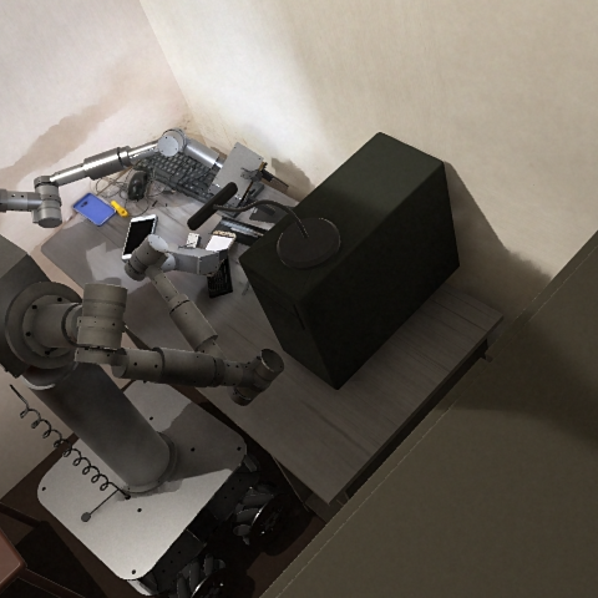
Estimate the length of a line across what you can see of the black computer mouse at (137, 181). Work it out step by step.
True span ≈ 9.4 cm
Edges: (133, 200), (140, 170)
Apparent span = √((140 - 133)² + (200 - 170)²) = 31 px
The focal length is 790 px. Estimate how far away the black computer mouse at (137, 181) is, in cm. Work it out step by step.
Distance = focal length × true span / apparent span = 790 × 9.4 / 31 = 239.5 cm
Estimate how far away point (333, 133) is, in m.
1.887
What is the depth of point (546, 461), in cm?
81.7
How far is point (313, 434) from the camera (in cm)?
169.2
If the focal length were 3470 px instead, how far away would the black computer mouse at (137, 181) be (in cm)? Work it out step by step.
Distance = focal length × true span / apparent span = 3470 × 9.4 / 31 = 1052.2 cm
